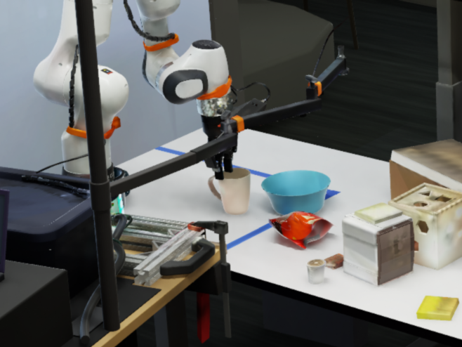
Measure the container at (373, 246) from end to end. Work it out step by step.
Real span ≈ 16.5 cm
Edges: (343, 249), (414, 249)
Apparent span = 414 - 343 = 71 px
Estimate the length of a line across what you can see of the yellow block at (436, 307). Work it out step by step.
Real span ≈ 8.1 cm
Edges: (419, 306), (456, 309)
Apparent span = √((456 - 419)² + (309 - 306)²) = 37 px
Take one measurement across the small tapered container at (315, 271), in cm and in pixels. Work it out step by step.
Real span ≈ 5.8 cm
Edges: (315, 259), (315, 284)
Apparent span = 284 - 259 = 25 px
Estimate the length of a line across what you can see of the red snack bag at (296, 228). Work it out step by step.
Real span ≈ 8.1 cm
Edges: (290, 240), (307, 212)
Apparent span = √((307 - 290)² + (240 - 212)²) = 33 px
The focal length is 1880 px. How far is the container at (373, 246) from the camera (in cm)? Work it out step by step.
Distance from the camera = focal length × real span / apparent span = 1880 × 16.5 / 71 = 436.9 cm
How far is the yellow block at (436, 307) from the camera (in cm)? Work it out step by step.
Distance from the camera = focal length × real span / apparent span = 1880 × 8.1 / 37 = 411.6 cm
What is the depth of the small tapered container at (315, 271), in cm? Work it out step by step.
Distance from the camera = focal length × real span / apparent span = 1880 × 5.8 / 25 = 436.2 cm
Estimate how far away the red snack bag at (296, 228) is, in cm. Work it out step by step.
Distance from the camera = focal length × real span / apparent span = 1880 × 8.1 / 33 = 461.5 cm
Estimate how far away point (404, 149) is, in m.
4.673
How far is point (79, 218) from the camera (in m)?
3.985
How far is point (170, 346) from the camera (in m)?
5.176
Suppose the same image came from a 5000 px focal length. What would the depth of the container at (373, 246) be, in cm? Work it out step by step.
Distance from the camera = focal length × real span / apparent span = 5000 × 16.5 / 71 = 1162.0 cm
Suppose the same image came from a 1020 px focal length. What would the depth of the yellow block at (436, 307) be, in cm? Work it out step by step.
Distance from the camera = focal length × real span / apparent span = 1020 × 8.1 / 37 = 223.3 cm
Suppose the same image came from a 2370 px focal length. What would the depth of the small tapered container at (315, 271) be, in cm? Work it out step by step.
Distance from the camera = focal length × real span / apparent span = 2370 × 5.8 / 25 = 549.8 cm
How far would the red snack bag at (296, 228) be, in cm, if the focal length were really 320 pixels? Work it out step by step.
Distance from the camera = focal length × real span / apparent span = 320 × 8.1 / 33 = 78.5 cm
